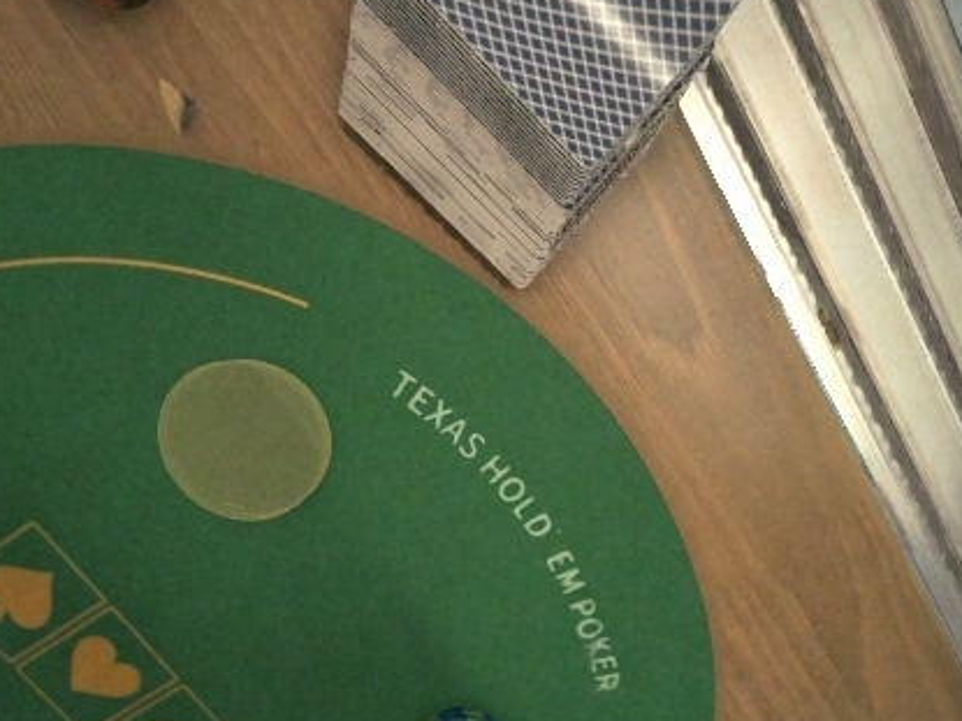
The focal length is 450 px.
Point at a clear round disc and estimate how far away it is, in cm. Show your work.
Position in the image: (219, 420)
Edges: (158, 439), (330, 439)
Size in pixels = 330 - 158 = 172 px
Real size: about 6.1 cm
Depth = focal length * real size / size in pixels = 450 * 6.1 / 172 = 16.0 cm
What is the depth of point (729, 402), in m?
0.177
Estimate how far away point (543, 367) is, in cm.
17.0
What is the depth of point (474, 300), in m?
0.165
